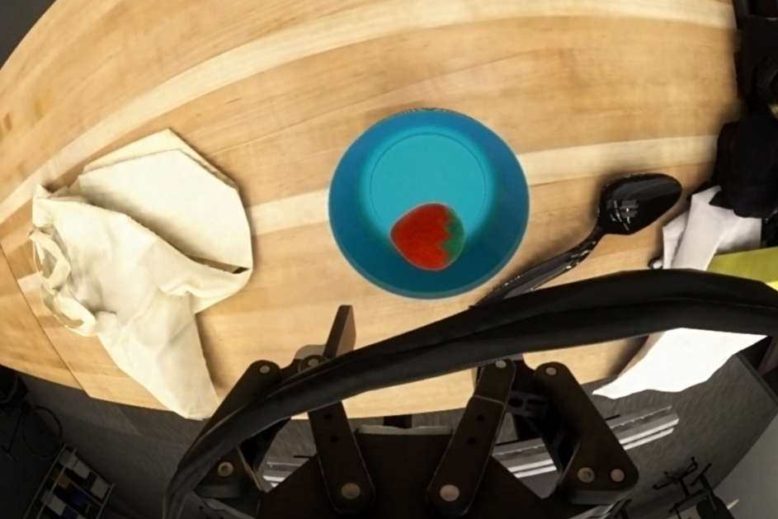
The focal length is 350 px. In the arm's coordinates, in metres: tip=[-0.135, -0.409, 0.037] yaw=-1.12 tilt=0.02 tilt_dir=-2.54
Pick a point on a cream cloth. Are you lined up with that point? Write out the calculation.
Cream cloth: at (142, 295)
Where the gripper would land: (413, 262)
Error right in the image ≈ -0.257 m
Error up in the image ≈ -0.048 m
Image right, in the arm's axes = (cos(yaw), sin(yaw)) = (cos(-1.12), sin(-1.12)) = (0.436, -0.900)
Image up, in the arm's axes = (-sin(yaw), cos(yaw)) = (0.900, 0.436)
Move = error right × image right + error up × image up = -0.257 × (0.436, -0.900) + (-0.048) × (0.900, 0.436) = (-0.155, 0.210) m
New position = tip + move = (-0.135, -0.409) + (-0.155, 0.210) = (-0.290, -0.199) m
Distance to move = √((-0.155)² + 0.210²) = 0.261 m
Lined up (within 0.02 m)? 0.261 ≥ 0.02, so no
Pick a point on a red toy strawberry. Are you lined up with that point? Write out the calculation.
Red toy strawberry: at (422, 234)
Where the gripper would land: (413, 262)
Error right in the image ≈ 0.006 m
Error up in the image ≈ 0.022 m
Image right, in the arm's axes = (cos(yaw), sin(yaw)) = (cos(-1.12), sin(-1.12)) = (0.436, -0.900)
Image up, in the arm's axes = (-sin(yaw), cos(yaw)) = (0.900, 0.436)
Move = error right × image right + error up × image up = 0.006 × (0.436, -0.900) + 0.022 × (0.900, 0.436) = (0.022, 0.004) m
New position = tip + move = (-0.135, -0.409) + (0.022, 0.004) = (-0.113, -0.405) m
Distance to move = √(0.022² + 0.004²) = 0.022 m
Lined up (within 0.02 m)? 0.022 ≥ 0.02, so no
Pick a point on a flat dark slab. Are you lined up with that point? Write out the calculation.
Flat dark slab: at (741, 10)
Where the gripper would land: (413, 262)
Error right in the image ≈ 0.301 m
Error up in the image ≈ 0.230 m
Image right, in the arm's axes = (cos(yaw), sin(yaw)) = (cos(-1.12), sin(-1.12)) = (0.436, -0.900)
Image up, in the arm's axes = (-sin(yaw), cos(yaw)) = (0.900, 0.436)
Move = error right × image right + error up × image up = 0.301 × (0.436, -0.900) + 0.230 × (0.900, 0.436) = (0.338, -0.171) m
New position = tip + move = (-0.135, -0.409) + (0.338, -0.171) = (0.203, -0.580) m
Distance to move = √(0.338² + (-0.171)²) = 0.379 m
Lined up (within 0.02 m)? 0.379 ≥ 0.02, so no
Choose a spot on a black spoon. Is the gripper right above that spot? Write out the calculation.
Black spoon: at (631, 199)
Where the gripper would land: (413, 262)
Error right in the image ≈ 0.186 m
Error up in the image ≈ 0.029 m
Image right, in the arm's axes = (cos(yaw), sin(yaw)) = (cos(-1.12), sin(-1.12)) = (0.436, -0.900)
Image up, in the arm's axes = (-sin(yaw), cos(yaw)) = (0.900, 0.436)
Move = error right × image right + error up × image up = 0.186 × (0.436, -0.900) + 0.029 × (0.900, 0.436) = (0.107, -0.155) m
New position = tip + move = (-0.135, -0.409) + (0.107, -0.155) = (-0.028, -0.564) m
Distance to move = √(0.107² + (-0.155)²) = 0.188 m
Lined up (within 0.02 m)? 0.188 ≥ 0.02, so no
